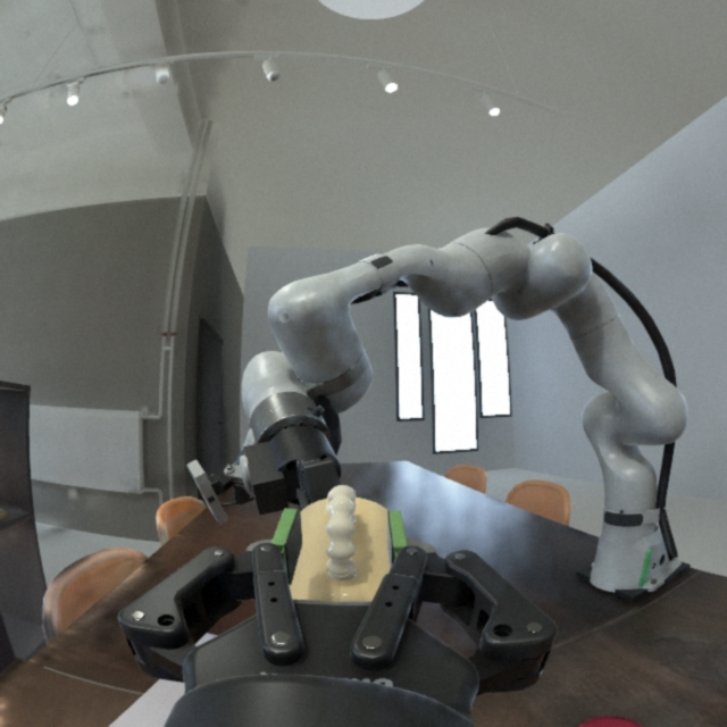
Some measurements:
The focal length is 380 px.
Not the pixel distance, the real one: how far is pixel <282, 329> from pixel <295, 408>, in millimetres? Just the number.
90
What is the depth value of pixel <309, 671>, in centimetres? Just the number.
7.6
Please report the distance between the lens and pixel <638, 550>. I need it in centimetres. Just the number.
49.7
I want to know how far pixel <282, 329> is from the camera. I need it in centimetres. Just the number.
41.6
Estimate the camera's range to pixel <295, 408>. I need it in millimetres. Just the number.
404
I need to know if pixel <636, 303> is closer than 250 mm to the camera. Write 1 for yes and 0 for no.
0
